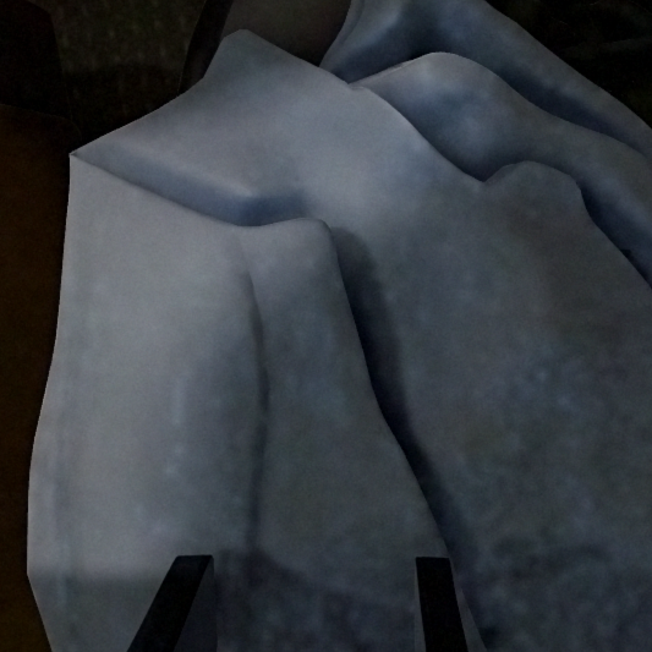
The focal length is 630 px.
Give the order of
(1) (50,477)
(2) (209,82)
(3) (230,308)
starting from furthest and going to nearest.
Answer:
(2) (209,82)
(1) (50,477)
(3) (230,308)

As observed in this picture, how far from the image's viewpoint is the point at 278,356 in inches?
5.13

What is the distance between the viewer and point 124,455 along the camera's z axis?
5.48 inches

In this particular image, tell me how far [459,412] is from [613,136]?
0.286ft

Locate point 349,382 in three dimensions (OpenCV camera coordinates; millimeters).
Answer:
(5, 11, 132)

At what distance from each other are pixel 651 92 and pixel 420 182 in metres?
0.092

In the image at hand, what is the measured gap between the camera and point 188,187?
153 mm

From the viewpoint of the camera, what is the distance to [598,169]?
0.470 feet

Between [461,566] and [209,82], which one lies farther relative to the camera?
[209,82]

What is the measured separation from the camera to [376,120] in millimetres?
141

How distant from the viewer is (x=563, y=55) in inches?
6.94

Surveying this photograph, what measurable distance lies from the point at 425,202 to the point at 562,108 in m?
0.056

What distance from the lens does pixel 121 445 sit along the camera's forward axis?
0.139 m

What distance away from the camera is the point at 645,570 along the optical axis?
16.2 centimetres

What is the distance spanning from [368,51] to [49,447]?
12.1 cm

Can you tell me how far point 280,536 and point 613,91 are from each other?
0.164 m

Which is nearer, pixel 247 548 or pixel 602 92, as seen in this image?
pixel 247 548

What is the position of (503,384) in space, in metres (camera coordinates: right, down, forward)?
(0.039, 0.013, 0.135)

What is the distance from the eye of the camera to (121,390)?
0.137m

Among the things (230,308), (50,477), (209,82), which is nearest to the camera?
(230,308)

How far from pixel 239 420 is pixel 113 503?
3.6 centimetres

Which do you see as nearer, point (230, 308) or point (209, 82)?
point (230, 308)

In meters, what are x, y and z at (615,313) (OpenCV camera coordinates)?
(0.067, -0.003, 0.139)
